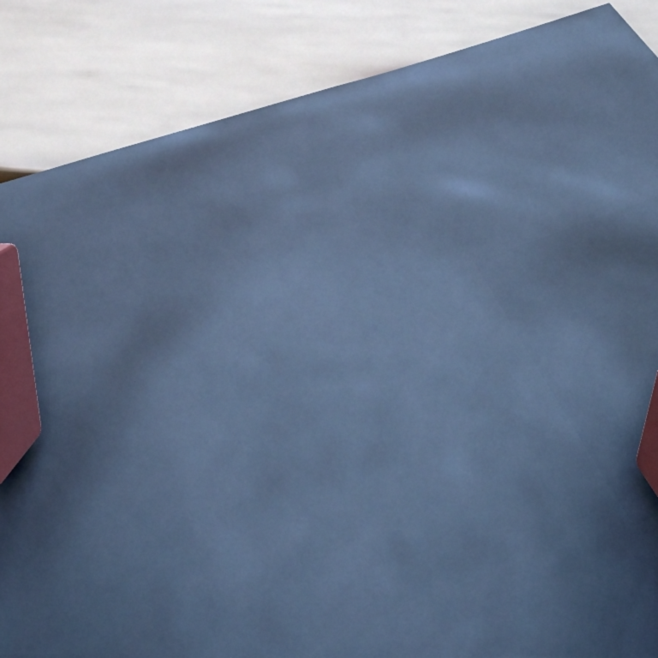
Operator: Tell me if point (562, 293) is beyond 5 cm from the camera.
Robot: Yep
Operator: Please verify whether the lens is less than 6 cm from point (280, 221).
Robot: Nope
Operator: Point (177, 152) farther than point (368, 574) by?
Robot: ~2.9 cm
